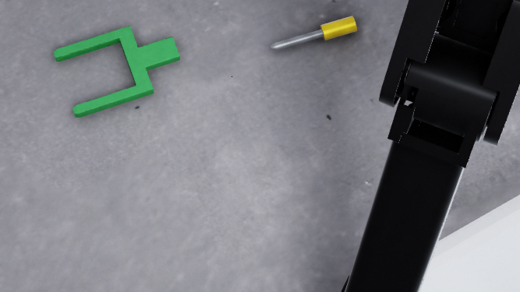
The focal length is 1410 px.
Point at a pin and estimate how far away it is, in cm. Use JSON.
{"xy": [344, 27], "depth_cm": 133.0}
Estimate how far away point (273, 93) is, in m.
1.318
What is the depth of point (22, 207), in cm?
126.9
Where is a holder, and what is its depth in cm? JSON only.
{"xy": [160, 51], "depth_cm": 132.1}
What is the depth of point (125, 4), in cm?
135.2
